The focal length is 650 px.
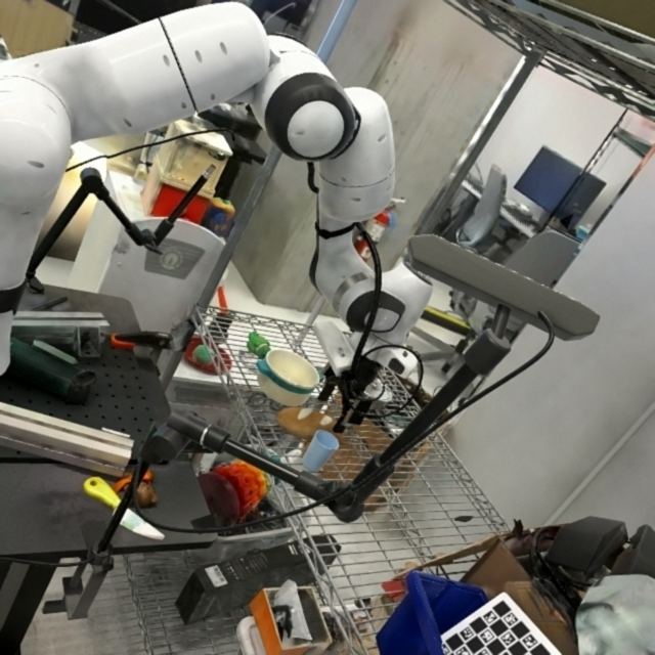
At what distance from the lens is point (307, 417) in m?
1.255

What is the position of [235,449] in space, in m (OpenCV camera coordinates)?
(-0.096, 0.129, 0.687)

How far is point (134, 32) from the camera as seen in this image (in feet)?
2.361

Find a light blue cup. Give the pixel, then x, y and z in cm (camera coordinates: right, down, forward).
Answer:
(317, 454), at (-1.8, 23.1, 118.3)

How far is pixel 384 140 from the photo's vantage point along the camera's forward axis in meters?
0.873

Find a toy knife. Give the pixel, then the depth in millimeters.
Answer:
[102,492], 870 millimeters

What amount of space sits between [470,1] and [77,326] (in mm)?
1012

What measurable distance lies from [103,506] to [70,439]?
0.099m

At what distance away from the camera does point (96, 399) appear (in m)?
1.012

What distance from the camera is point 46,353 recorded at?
98.2 cm

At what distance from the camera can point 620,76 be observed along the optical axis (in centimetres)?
114.0

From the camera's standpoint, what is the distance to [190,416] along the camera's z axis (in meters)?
0.702

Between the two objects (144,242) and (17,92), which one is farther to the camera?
(144,242)

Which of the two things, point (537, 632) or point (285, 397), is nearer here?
point (537, 632)

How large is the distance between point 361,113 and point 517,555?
71.7 centimetres

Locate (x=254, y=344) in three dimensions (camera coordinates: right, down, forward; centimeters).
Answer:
(-16.2, 3.7, 144.5)

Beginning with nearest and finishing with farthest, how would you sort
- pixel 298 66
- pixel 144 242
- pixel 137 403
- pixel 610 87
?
pixel 298 66, pixel 137 403, pixel 144 242, pixel 610 87

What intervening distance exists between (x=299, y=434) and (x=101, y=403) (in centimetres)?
39.1

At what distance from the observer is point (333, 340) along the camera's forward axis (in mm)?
1169
